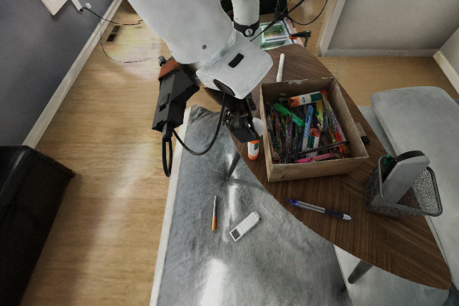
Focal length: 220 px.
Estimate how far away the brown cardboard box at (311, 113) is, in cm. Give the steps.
Physical span ≈ 25.0 cm
Edges: (308, 79), (319, 176)
Span in the image = √((319 - 308)² + (176 - 79)²) = 98 px
Depth = focal length · physical span / span in the image = 220 · 25.0 / 98 = 56.1 cm
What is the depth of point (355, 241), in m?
0.448
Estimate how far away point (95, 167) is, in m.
1.566
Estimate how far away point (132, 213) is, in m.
1.394
